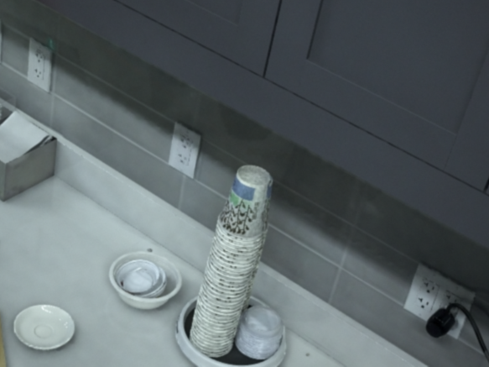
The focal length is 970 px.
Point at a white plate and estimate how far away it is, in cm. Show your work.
Pixel: (45, 334)
Opposite edges: (13, 327), (74, 327)
Apparent span = 74 - 13 = 61 px
Actual span ≈ 12.0 cm
Distance = focal length × actual span / apparent span = 970 × 12.0 / 61 = 190.8 cm
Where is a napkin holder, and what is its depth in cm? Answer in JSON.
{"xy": [38, 165], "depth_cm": 228.6}
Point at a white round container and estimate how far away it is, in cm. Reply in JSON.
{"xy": [131, 281], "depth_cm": 205.2}
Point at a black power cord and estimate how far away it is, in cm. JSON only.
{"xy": [443, 326], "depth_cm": 175.0}
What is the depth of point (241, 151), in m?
1.968
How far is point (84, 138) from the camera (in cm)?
226.8
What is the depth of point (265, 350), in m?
1.928
